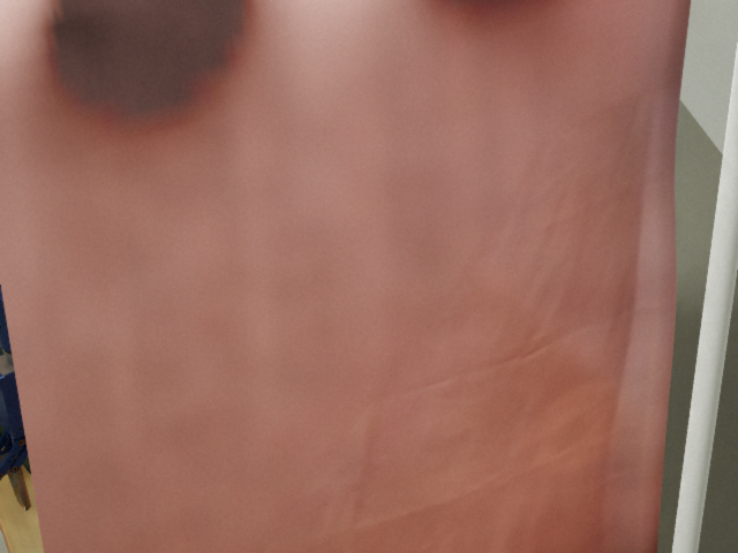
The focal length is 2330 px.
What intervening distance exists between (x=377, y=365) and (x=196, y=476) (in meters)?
0.20

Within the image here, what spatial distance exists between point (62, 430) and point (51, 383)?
61mm

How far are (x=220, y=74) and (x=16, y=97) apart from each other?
169 mm

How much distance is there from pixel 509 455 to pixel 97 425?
0.47m

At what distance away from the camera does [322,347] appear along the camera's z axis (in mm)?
2096

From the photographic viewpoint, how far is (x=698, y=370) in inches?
86.99

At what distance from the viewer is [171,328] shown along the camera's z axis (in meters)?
2.00

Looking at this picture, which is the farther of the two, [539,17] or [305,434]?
[305,434]

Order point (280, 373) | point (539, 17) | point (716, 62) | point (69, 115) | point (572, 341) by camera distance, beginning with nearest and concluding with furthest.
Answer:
1. point (69, 115)
2. point (539, 17)
3. point (280, 373)
4. point (572, 341)
5. point (716, 62)

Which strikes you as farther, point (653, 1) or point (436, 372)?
point (436, 372)

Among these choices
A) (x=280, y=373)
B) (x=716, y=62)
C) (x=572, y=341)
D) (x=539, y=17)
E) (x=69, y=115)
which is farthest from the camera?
(x=716, y=62)

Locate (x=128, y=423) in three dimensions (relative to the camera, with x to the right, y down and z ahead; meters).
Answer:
(-0.212, 0.130, 2.057)

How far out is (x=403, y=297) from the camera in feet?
6.87

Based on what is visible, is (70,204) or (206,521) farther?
(206,521)

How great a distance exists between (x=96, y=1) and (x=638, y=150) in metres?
0.60

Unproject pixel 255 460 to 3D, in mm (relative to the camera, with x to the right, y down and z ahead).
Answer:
(-105, 171, 2160)

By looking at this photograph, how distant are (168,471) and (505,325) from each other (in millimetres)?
341

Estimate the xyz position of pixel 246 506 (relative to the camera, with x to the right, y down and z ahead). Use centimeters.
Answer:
(-11.6, 21.7, 219.7)

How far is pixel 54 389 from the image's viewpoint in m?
1.99

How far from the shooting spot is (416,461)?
2255mm

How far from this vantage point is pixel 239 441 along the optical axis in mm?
2135

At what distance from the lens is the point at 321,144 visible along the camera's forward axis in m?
1.94

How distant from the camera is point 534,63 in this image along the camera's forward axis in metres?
1.99
